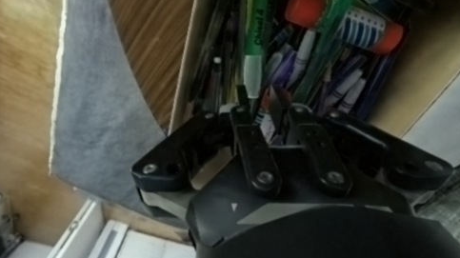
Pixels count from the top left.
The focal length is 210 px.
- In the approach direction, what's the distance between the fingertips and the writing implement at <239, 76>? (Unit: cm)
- 5.9 centimeters
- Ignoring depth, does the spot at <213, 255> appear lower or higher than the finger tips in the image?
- Lower
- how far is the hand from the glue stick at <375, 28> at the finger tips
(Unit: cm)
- 12.1 centimeters
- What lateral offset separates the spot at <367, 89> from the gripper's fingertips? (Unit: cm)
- Right 12.1 centimeters
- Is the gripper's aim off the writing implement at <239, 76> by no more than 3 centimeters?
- Yes
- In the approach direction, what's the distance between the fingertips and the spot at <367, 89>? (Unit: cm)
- 5.0 centimeters
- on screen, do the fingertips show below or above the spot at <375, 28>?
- Below
